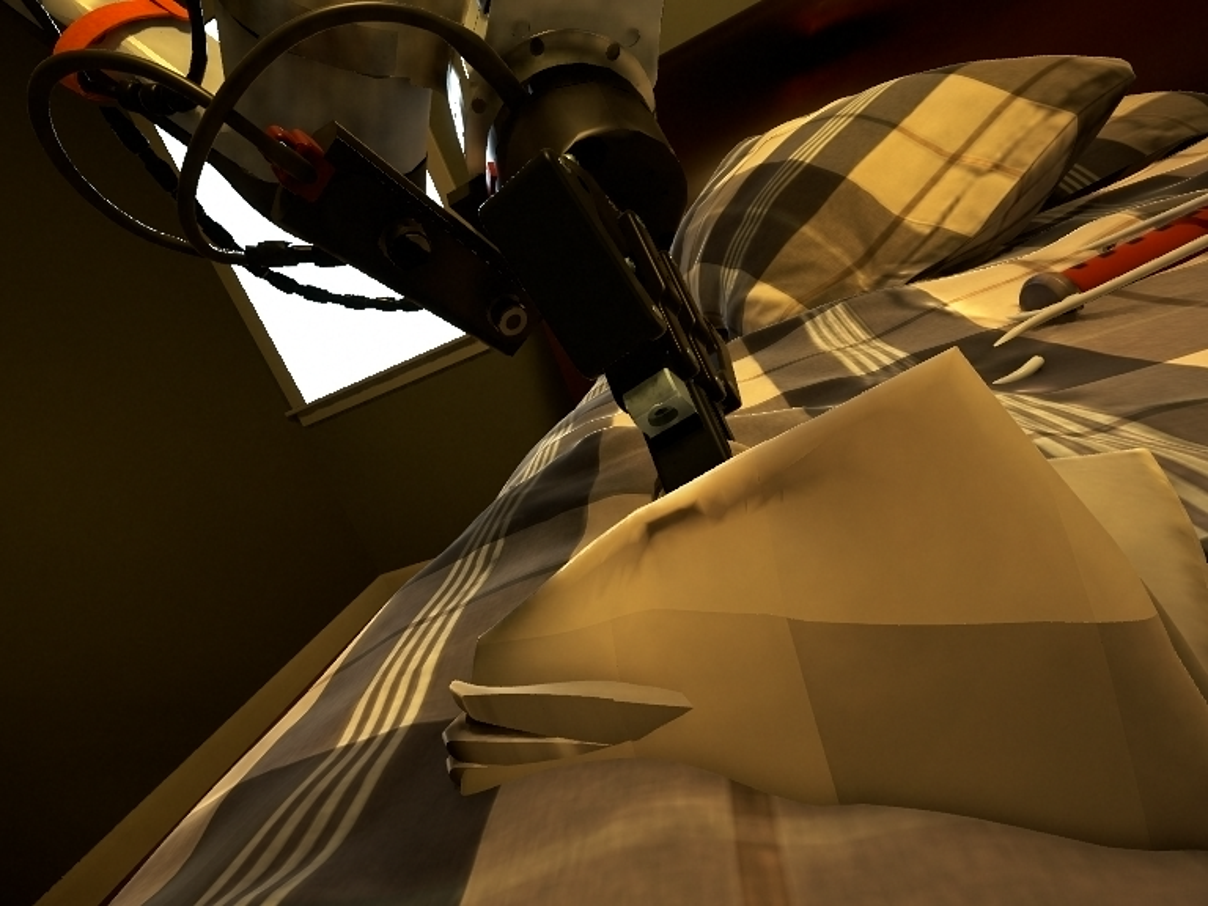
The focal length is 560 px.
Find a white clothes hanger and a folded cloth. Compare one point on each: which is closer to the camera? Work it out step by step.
White clothes hanger: pixel (1049, 310), depth ≈ 39.2 cm
Folded cloth: pixel (971, 655), depth ≈ 10.1 cm
Comparison: 10.1 < 39.2
Closer: folded cloth
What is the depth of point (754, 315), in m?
0.66
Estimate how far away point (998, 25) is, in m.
1.12
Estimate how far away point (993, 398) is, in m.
0.10
